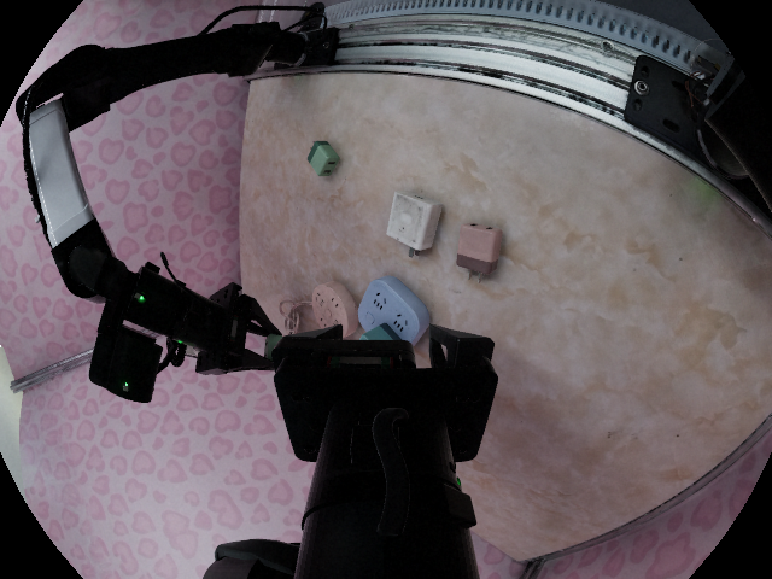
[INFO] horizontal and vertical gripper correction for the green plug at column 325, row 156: Left 90 millimeters; up 162 millimeters
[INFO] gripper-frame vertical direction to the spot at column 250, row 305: Down
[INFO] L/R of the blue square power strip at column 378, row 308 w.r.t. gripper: Left
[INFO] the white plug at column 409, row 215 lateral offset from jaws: Right 27 millimeters
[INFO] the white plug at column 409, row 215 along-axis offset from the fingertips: 128 millimeters
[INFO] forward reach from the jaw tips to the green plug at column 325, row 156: 235 millimeters
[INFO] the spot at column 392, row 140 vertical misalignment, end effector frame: Up 174 millimeters
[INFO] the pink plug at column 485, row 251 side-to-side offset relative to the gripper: Right 99 millimeters
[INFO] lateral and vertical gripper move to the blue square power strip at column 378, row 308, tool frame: Left 11 millimeters; down 51 millimeters
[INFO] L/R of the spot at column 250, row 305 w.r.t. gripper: Left
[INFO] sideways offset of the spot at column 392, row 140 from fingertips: Right 9 millimeters
